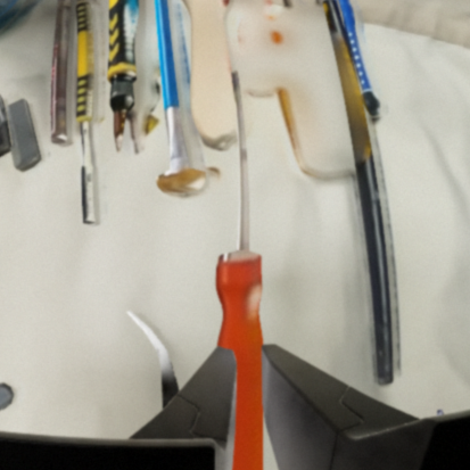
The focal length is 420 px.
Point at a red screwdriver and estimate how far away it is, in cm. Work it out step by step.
Position in the image: (242, 301)
Opposite edges: (215, 285), (261, 284)
Size in pixels = √((261 − 215)² + (285 − 284)²) = 46 px
Actual size ≈ 1.2 cm
Distance from the camera = focal length × actual size ÷ size in pixels = 420 × 1.2 ÷ 46 = 11.0 cm
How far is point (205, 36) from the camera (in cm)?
17.8
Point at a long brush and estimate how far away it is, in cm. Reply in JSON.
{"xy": [357, 125], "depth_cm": 16.7}
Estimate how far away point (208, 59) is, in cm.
17.5
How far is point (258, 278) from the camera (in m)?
0.11
